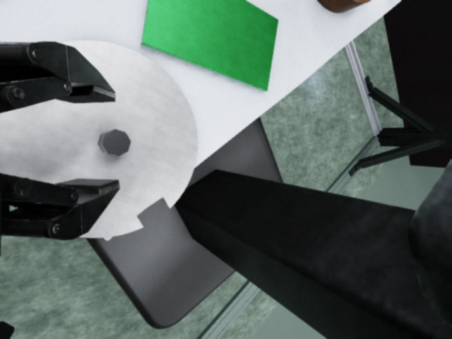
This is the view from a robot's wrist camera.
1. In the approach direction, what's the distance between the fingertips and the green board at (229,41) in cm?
14.6 centimetres more.
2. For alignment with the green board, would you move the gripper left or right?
Right for the green board.
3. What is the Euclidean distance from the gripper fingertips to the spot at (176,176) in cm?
11.3 centimetres away.
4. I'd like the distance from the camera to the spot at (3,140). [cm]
Depth: 19.4 centimetres.
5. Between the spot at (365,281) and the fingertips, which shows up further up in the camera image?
In the camera image, the fingertips appear further up.
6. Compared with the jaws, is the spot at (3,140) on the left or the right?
Confirmed: left.
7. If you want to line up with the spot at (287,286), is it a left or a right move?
Hmm, right.
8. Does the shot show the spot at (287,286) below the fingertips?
Yes.
